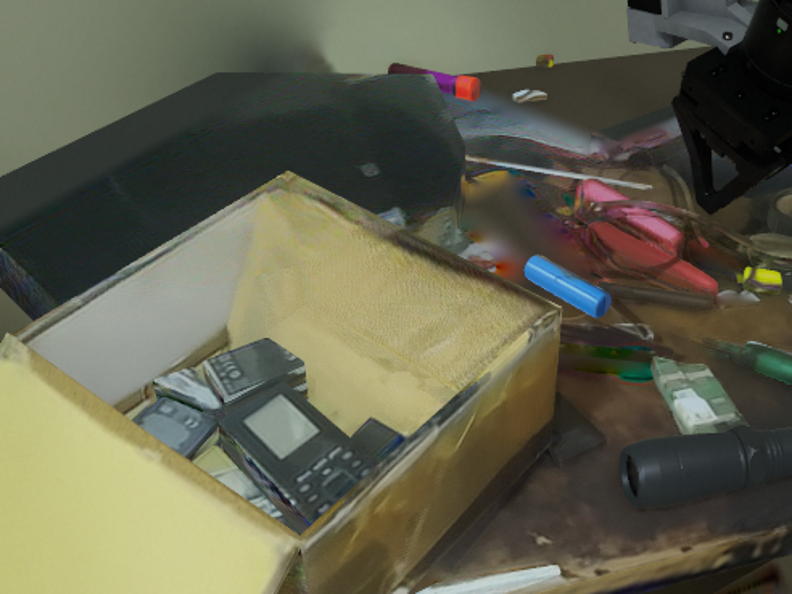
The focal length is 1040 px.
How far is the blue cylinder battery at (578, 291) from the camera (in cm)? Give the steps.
True size ≈ 6.7 cm
Opposite edges: (526, 263), (608, 308)
Apparent size = √((608 - 526)² + (308 - 263)²) = 94 px
Depth = focal length × true size / apparent size = 1040 × 6.7 / 94 = 74.1 cm
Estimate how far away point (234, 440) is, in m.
0.56
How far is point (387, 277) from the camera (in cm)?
62.1
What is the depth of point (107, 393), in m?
0.58
